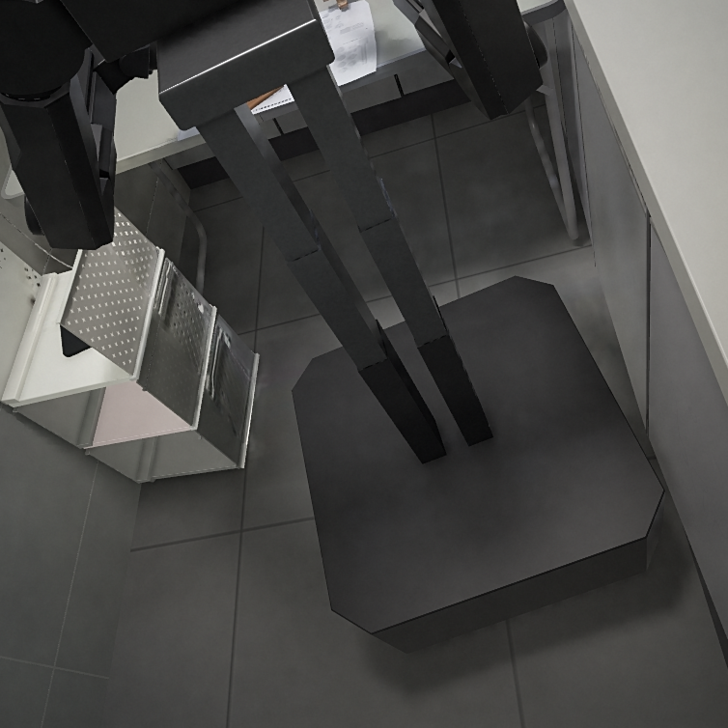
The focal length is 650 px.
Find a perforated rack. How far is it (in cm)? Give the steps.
Position in the image: (142, 424)
Edges: (58, 436), (165, 252)
Apparent span = sqrt((165 - 58)**2 + (436 - 252)**2) = 213 px
True span ~ 48.3 cm
Depth = focal length * true span / apparent span = 650 * 48.3 / 213 = 147.4 cm
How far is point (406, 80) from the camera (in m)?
2.048
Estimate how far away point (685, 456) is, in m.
0.974
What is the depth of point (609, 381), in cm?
147.4
